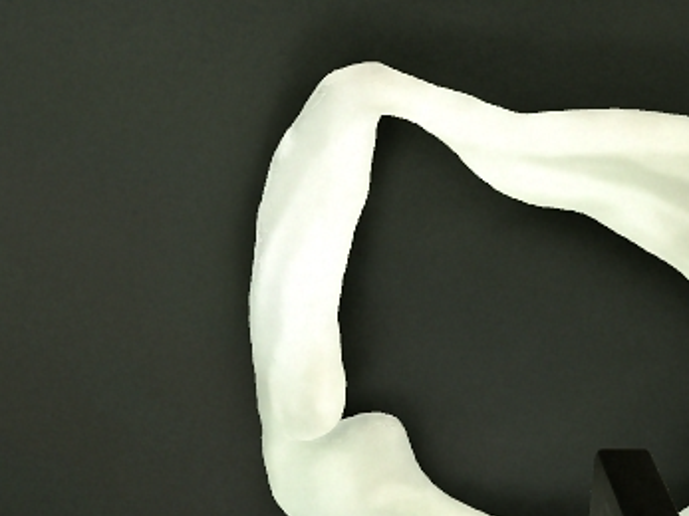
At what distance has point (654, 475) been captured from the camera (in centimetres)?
17.9

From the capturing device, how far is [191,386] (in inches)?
12.71

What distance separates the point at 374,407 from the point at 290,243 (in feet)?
0.169

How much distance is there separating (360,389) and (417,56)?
0.079 metres

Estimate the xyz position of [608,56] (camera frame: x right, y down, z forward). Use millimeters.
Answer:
(55, -42, 296)

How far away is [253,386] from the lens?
1.061 feet

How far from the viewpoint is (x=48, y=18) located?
28.7 centimetres

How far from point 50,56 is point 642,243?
128mm

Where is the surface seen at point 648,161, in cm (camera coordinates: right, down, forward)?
(5.9, -1.9, 27.9)

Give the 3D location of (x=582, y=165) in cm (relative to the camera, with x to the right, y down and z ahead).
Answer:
(4.7, -1.8, 28.0)

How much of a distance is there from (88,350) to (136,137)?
0.052 m

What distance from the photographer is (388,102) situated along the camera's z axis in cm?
27.8

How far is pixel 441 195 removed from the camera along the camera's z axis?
30.7 cm

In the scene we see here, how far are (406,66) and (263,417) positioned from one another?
0.289 feet

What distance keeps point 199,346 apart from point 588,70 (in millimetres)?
104

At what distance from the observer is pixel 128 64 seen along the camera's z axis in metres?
0.292

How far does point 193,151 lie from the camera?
30.0 cm

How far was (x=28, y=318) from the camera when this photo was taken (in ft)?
1.030
